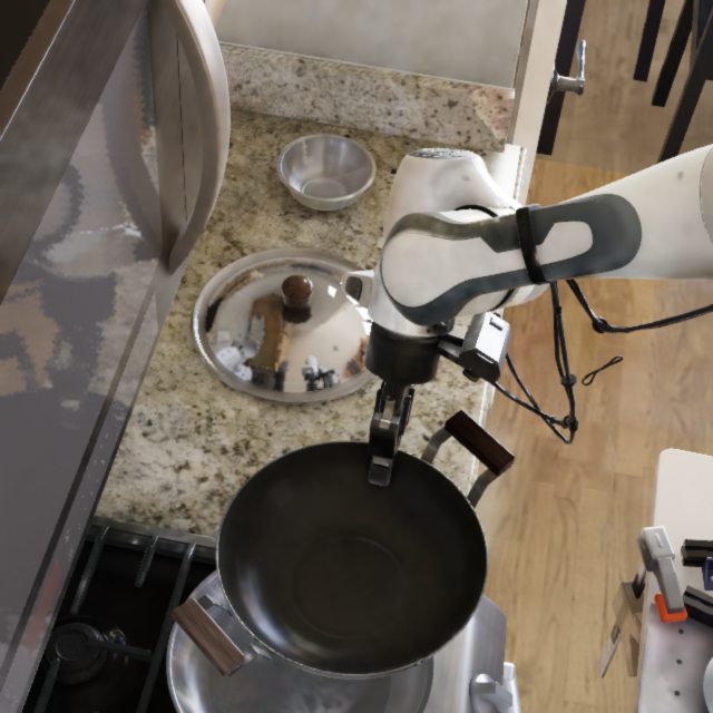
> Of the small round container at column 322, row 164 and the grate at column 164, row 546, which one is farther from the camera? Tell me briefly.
The small round container, I'd say.
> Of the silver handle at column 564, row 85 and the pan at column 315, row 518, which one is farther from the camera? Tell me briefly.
The silver handle, I'd say.
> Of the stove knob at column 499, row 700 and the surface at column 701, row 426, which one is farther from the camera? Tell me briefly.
The surface at column 701, row 426, I'd say.
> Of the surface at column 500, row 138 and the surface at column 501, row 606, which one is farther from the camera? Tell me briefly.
The surface at column 501, row 606, I'd say.
